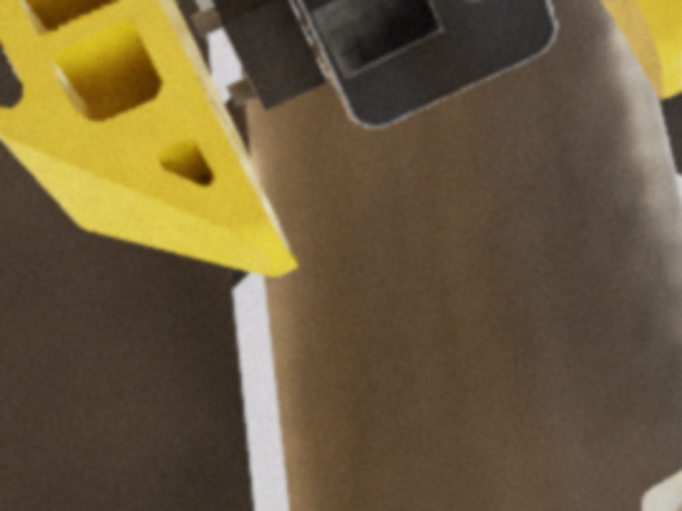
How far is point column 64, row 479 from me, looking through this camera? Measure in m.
1.14
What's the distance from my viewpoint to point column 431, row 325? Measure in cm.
65
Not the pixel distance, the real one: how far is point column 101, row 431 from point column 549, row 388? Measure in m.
0.59
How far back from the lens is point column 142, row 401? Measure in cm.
120
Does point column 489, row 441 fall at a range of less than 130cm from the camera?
yes
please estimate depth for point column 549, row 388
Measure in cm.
64
